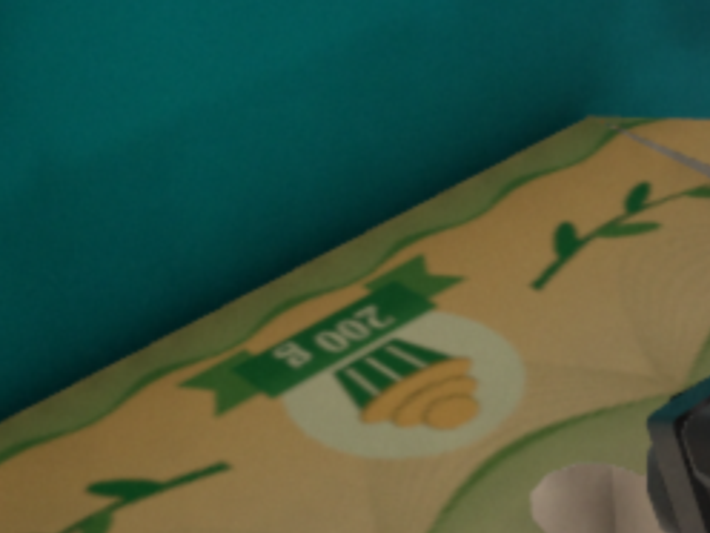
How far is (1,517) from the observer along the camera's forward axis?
0.188 m

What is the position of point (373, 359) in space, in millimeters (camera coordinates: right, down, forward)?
(3, 13, 209)

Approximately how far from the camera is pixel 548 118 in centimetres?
25.9

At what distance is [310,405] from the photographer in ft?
0.663

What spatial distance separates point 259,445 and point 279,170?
0.048 metres

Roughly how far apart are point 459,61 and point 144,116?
0.190 ft

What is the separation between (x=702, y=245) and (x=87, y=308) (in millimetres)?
89

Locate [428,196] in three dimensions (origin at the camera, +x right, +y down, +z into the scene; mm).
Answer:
(12, -11, 247)

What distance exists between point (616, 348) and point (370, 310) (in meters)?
0.035

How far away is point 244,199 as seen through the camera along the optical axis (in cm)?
22.3

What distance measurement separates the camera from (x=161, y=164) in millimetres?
211

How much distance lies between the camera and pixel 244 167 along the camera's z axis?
0.725ft

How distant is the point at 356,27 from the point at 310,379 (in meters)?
0.055

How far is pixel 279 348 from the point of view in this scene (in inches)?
8.40

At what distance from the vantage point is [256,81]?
21.8 cm

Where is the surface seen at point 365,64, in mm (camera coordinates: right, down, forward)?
(1, -30, 230)

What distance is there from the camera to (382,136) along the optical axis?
0.775 feet
